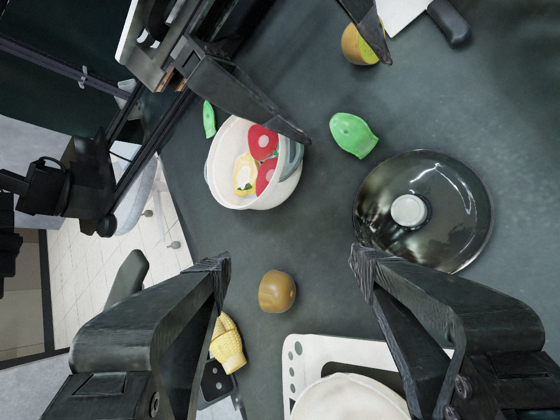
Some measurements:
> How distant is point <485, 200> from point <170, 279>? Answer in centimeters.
roughly 23.0 cm
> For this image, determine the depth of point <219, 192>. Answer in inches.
The camera is 14.0 in from point <219, 192>.
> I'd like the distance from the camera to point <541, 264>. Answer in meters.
The camera is 0.206 m from point <541, 264>.
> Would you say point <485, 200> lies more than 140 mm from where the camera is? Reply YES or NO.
YES.
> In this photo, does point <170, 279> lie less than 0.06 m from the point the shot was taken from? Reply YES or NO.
NO.
